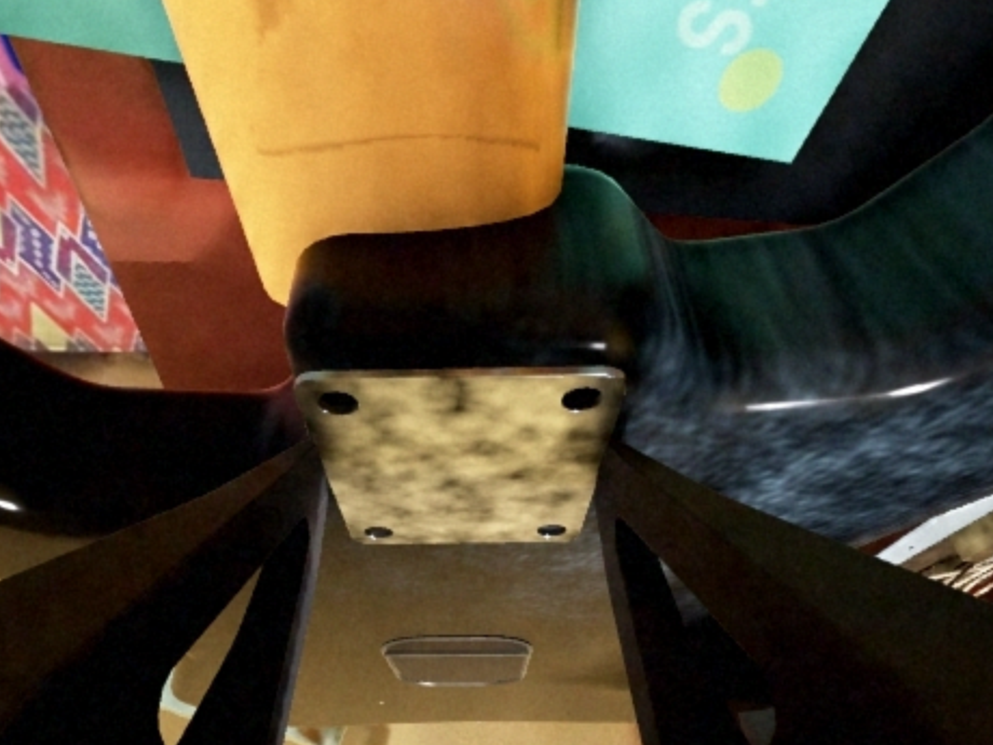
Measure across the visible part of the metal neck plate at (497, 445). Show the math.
True size ≈ 5.0 cm
Edges: (322, 457), (604, 453)
Size in pixels = √((604 − 322)² + (457 − 453)²) = 282 px
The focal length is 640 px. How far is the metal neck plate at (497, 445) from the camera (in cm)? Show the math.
Distance from the camera = focal length × true size ÷ size in pixels = 640 × 5.0 ÷ 282 = 11.3 cm
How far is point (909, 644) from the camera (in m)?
0.046
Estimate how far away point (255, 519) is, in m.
0.080
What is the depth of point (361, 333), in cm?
9.3
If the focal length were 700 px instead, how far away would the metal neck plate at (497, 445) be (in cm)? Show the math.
Distance from the camera = focal length × true size ÷ size in pixels = 700 × 5.0 ÷ 282 = 12.4 cm
